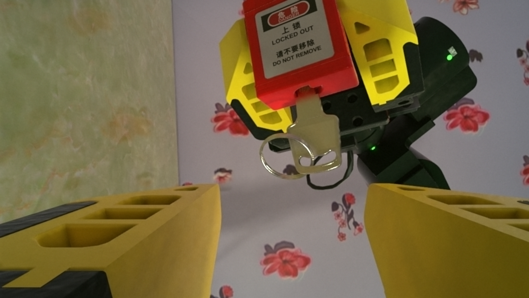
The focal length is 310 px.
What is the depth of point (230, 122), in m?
0.754
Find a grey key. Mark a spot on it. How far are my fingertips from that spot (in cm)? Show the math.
Where the fingertips would meet: pixel (293, 202), depth ≈ 9.5 cm
Grey key: pixel (304, 137), depth ≈ 12.0 cm
Forward = object depth - fingertip depth = 12.0 - 9.5 = 2.5 cm
Right of the fingertips ≈ 0.7 cm
Down from the fingertips ≈ -2.1 cm
Total distance = √(forward² + right² + down²) = √(2.5² + 0.7² + (-2.1)²) = 3.3 cm
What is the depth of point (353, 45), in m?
0.132
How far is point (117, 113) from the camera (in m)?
0.398
